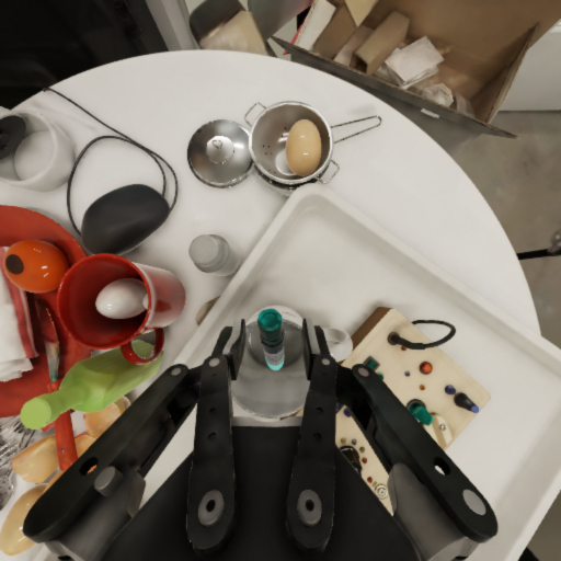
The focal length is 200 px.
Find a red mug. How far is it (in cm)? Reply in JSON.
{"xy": [169, 292], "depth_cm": 22.4}
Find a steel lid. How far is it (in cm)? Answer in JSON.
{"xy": [212, 163], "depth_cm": 25.9}
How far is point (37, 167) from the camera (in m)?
0.27
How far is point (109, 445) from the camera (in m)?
0.07
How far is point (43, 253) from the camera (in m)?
0.23
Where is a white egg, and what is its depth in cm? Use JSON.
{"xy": [118, 293], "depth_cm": 21.0}
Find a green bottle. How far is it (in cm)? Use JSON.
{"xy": [84, 385], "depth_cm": 17.4}
